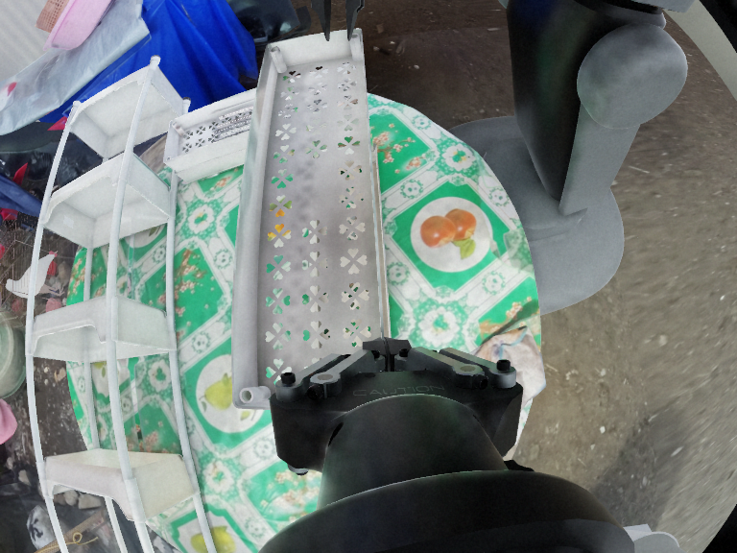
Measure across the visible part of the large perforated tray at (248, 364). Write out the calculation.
Physical span ≈ 10.5 cm
Edges: (237, 221), (376, 216)
Span in pixels = √((376 - 237)² + (221 - 216)²) = 139 px
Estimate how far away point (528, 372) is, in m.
0.399
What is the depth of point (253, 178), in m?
0.258
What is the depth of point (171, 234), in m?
0.500
